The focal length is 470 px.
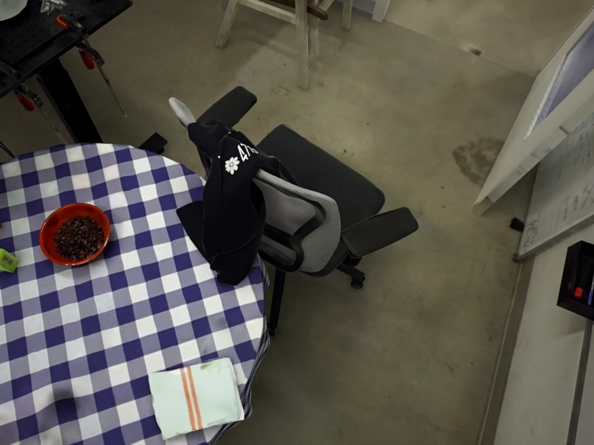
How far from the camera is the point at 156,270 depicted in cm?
116.9

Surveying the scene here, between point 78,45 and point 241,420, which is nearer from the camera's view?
point 241,420

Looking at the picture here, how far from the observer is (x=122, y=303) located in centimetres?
112.8

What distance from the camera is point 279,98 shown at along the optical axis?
2.343m

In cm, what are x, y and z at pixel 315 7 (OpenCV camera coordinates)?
(8.0, -90.7, 197.5)

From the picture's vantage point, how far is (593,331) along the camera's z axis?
1373 mm

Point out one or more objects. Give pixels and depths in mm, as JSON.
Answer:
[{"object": "black garment", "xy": [231, 240], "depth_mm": 1028}, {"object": "wooden chair", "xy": [312, 43], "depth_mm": 2171}, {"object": "red bowl", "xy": [63, 214], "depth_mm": 1164}, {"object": "dark brown chunks", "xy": [90, 243], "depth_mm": 1160}, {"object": "office chair", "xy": [326, 222], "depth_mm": 1096}]

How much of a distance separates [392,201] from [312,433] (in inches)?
41.38

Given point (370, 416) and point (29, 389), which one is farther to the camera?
point (370, 416)

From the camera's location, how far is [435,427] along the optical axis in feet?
5.834

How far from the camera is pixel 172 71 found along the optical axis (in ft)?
7.703

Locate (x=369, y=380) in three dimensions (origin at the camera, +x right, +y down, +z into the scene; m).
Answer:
(0.282, 0.617, 1.826)

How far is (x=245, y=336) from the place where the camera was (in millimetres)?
1123

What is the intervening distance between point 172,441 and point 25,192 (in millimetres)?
734

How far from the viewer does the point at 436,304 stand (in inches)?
77.92

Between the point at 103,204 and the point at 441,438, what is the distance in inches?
57.57

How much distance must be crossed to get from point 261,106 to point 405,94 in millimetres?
753

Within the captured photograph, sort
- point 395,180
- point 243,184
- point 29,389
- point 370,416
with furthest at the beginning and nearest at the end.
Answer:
point 395,180
point 370,416
point 29,389
point 243,184
